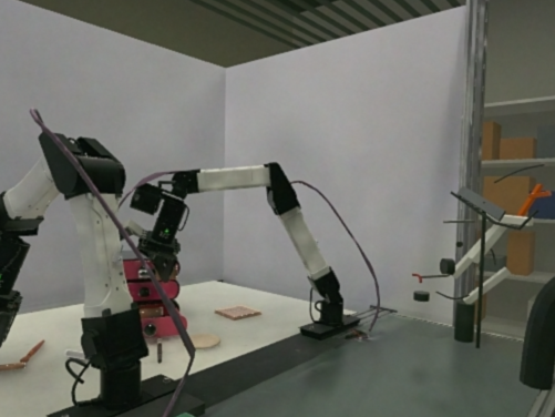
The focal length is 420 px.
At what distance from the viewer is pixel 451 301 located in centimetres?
123.1

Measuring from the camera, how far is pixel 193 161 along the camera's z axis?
5.734 ft

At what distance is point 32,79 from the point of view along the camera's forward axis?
1297 millimetres

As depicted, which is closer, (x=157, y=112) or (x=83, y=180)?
(x=83, y=180)

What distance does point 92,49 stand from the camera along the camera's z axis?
1.429 metres

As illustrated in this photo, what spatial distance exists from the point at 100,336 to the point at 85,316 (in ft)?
0.151

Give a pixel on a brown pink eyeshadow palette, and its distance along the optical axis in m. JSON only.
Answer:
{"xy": [229, 314], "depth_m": 1.242}

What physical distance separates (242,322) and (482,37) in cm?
105.6

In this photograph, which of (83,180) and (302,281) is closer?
(83,180)

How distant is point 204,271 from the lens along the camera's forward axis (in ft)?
5.928

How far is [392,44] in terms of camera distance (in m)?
1.353

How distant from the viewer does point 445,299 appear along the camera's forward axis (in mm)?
1242

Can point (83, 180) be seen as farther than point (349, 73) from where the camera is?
No

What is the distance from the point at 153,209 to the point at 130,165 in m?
0.584

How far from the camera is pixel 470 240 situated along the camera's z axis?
3.985 ft

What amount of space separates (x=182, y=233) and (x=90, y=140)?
0.984 m

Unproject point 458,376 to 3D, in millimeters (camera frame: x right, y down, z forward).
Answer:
(369, 343, 844)

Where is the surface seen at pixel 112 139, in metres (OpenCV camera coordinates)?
(-0.572, -0.239, 1.488)
